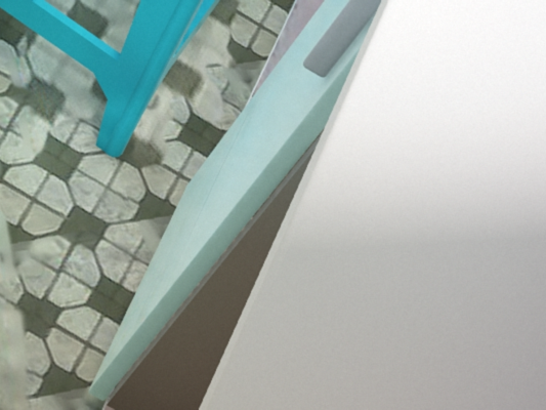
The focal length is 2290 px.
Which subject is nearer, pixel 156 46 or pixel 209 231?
pixel 209 231

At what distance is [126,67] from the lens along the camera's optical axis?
2.400 metres

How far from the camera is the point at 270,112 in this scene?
205.6cm

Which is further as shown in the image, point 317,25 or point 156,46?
point 156,46

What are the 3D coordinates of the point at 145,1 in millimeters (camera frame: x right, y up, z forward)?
(-129, 207, 2331)

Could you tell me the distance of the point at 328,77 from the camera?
181.9 cm

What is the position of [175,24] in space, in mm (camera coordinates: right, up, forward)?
(-99, 184, 2330)

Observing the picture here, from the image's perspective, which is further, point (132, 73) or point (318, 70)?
point (132, 73)

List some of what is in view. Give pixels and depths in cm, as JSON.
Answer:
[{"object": "blue plastic stool", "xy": [132, 81], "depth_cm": 240.9}, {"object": "mint cupboard", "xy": [312, 97], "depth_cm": 184.0}]

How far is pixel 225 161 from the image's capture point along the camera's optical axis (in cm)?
218.5

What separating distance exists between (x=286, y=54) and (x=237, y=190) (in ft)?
0.805

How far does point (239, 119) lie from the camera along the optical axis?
2273 mm

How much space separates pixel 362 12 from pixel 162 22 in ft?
1.997

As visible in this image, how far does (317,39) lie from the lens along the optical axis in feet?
6.636

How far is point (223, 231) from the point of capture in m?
1.970

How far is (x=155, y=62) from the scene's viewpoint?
237.5cm

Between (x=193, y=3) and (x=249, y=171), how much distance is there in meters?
0.382

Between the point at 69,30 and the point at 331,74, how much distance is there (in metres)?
0.648
